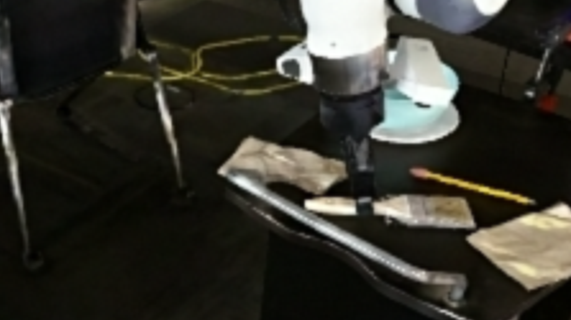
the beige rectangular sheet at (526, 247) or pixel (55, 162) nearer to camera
The closer one is the beige rectangular sheet at (526, 247).
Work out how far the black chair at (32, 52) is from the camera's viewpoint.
Maybe 1.80 metres.
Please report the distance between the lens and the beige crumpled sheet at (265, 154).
1.10 metres or so.
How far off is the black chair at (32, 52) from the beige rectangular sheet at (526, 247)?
~1.26 metres
